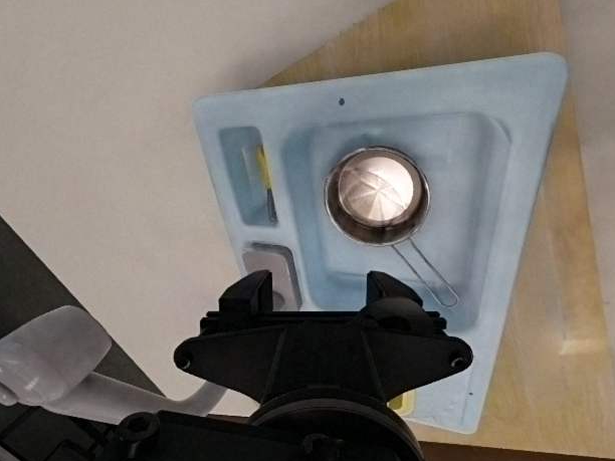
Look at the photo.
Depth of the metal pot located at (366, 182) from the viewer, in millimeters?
approximately 293 mm
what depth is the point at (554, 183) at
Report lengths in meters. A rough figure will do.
approximately 0.26 m
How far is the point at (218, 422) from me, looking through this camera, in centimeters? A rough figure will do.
approximately 5 cm
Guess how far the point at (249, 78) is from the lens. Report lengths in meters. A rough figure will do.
approximately 0.33 m
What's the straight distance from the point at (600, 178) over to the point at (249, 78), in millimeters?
approximately 359 mm
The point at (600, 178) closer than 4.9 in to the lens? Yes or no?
no
